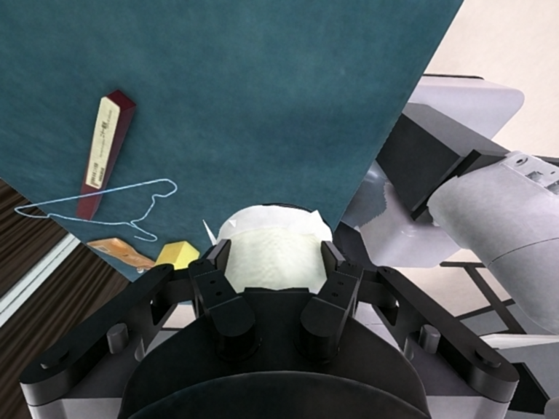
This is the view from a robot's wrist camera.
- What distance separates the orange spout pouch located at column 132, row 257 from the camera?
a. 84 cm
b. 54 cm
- b
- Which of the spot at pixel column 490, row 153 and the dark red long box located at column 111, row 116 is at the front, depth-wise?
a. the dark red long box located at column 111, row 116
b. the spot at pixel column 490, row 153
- a
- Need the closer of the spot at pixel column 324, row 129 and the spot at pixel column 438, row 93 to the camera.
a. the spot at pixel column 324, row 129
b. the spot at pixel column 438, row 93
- a
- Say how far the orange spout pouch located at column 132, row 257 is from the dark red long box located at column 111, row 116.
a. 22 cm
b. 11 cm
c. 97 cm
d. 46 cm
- d
